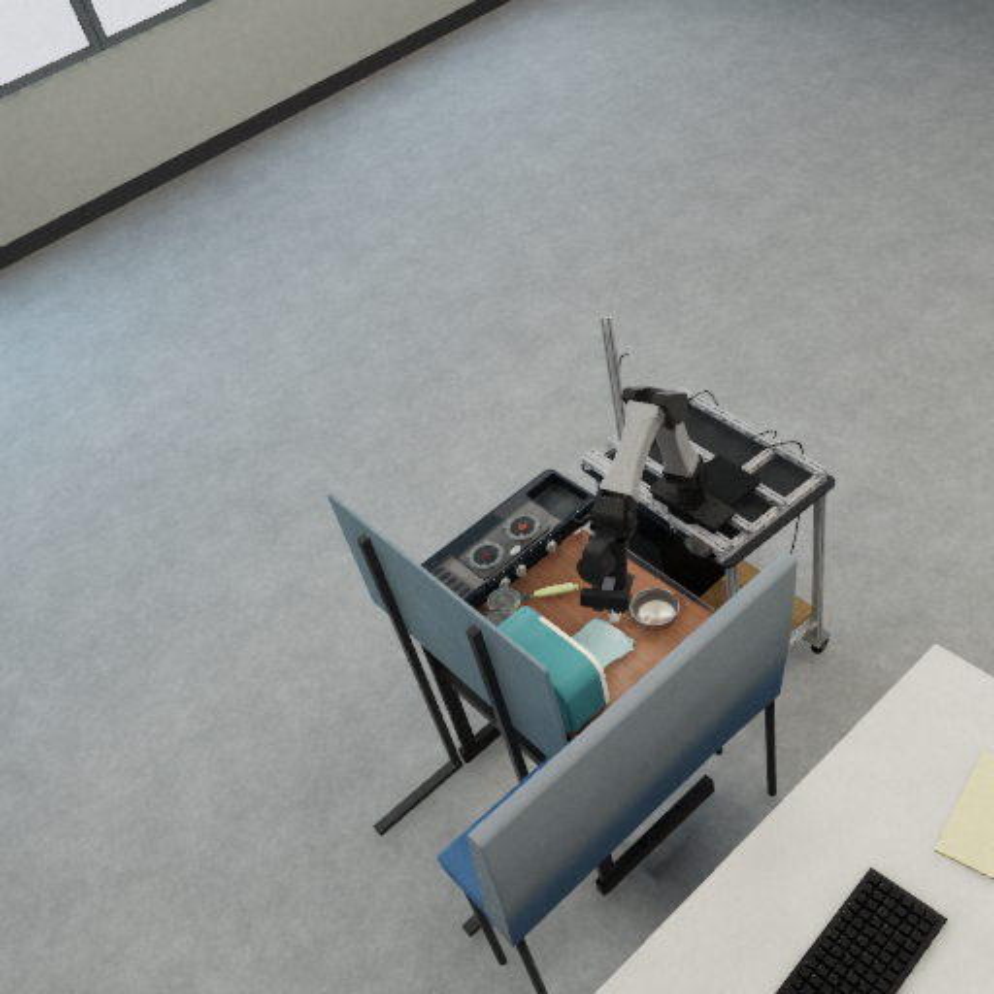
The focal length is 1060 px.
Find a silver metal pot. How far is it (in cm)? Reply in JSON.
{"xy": [651, 608], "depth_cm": 219.6}
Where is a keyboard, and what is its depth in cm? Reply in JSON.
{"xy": [899, 927], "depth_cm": 161.7}
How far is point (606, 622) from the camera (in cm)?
218.8
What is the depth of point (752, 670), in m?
2.074
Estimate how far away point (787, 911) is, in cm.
167.9
